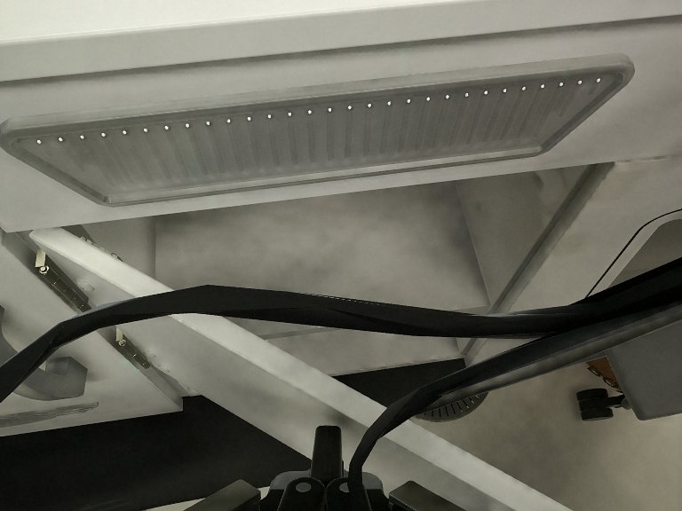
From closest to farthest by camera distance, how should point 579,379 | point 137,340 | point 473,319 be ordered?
point 473,319 → point 137,340 → point 579,379

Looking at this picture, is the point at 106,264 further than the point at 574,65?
Yes

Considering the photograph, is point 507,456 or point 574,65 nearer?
point 574,65

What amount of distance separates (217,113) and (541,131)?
11.3cm

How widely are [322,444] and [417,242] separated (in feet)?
0.789

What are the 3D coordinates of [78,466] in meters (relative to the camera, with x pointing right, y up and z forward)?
(-0.229, -0.184, 0.483)

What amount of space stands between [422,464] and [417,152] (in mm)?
107

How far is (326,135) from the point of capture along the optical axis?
180mm

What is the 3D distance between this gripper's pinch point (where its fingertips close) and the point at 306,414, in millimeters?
20

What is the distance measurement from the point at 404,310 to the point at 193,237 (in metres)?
0.322

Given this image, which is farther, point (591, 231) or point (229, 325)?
point (591, 231)

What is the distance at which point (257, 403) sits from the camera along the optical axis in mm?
265

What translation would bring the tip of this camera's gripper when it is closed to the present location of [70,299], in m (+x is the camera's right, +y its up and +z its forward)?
(-0.118, 0.053, 0.044)

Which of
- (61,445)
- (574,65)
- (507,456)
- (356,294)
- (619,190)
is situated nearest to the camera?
(574,65)

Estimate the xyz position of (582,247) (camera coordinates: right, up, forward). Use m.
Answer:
(0.129, 0.004, 0.296)

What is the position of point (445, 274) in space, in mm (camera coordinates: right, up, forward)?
(75, -14, 397)

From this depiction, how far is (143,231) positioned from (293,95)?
26.3cm

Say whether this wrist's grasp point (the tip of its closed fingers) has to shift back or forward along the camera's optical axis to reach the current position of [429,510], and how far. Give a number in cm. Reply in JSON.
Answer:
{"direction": "back", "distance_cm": 5.9}

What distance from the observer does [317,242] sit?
0.407 m

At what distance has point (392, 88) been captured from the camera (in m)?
0.164

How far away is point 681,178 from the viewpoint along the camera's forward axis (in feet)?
0.806

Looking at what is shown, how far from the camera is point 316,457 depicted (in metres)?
0.180

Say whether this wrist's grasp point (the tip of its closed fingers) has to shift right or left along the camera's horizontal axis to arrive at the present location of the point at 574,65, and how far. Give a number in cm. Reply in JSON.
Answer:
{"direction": "right", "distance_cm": 7.6}

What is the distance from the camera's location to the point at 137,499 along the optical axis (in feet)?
1.548

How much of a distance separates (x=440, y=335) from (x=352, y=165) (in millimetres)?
101

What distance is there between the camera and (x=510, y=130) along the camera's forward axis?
0.634 feet

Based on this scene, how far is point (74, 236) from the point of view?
21.3 centimetres
